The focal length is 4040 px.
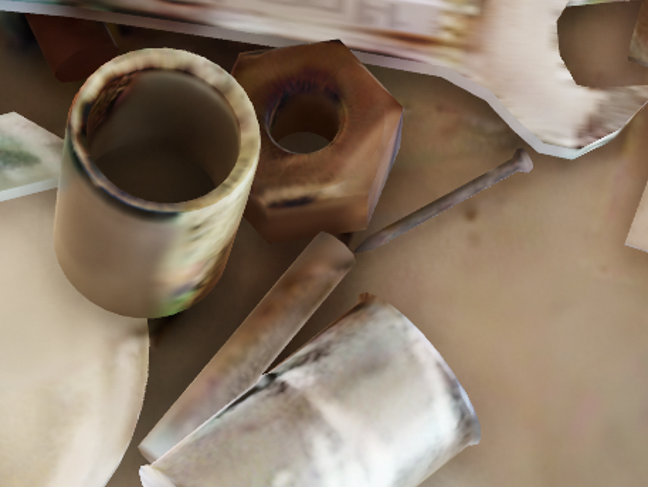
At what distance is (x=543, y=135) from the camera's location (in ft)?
2.092

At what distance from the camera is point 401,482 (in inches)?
23.70

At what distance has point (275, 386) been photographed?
1.970 ft

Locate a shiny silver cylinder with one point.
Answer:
(349, 456)

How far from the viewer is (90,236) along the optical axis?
606 millimetres

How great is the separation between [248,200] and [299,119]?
19 millimetres

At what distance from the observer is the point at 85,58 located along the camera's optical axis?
0.641 metres

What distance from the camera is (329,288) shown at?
62.9cm

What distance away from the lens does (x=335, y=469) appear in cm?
59.4

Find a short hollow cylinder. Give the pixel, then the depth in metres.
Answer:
[162,195], 0.623 metres

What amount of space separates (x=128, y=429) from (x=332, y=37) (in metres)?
0.071

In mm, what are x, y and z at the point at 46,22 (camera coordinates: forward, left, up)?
(641, 44, 35)

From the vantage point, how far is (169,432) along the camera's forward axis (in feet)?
2.021

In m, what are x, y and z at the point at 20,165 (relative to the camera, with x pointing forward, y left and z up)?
(0.626, 0.047, 0.012)

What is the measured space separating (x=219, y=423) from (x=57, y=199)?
45 mm

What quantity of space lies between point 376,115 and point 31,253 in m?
0.058
